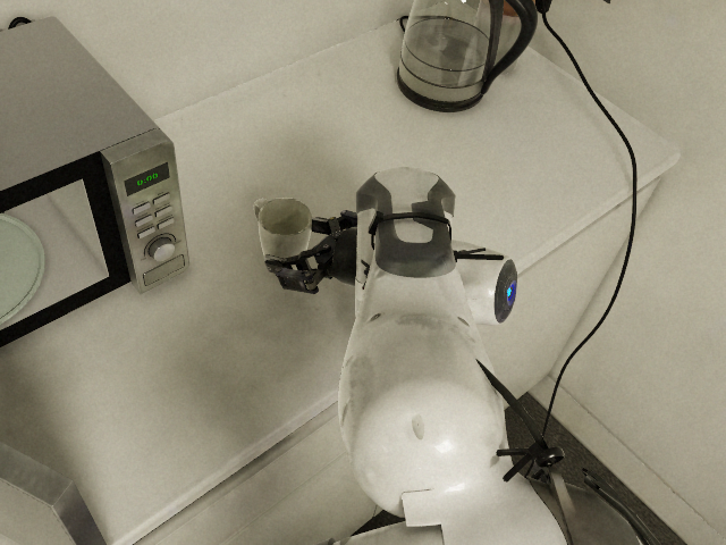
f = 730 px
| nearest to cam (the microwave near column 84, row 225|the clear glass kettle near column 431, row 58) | the microwave |
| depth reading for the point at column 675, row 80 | 1.23 metres |
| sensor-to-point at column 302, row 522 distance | 1.26 metres |
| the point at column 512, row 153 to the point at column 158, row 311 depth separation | 0.27 metres |
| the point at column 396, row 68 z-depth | 1.36 metres |
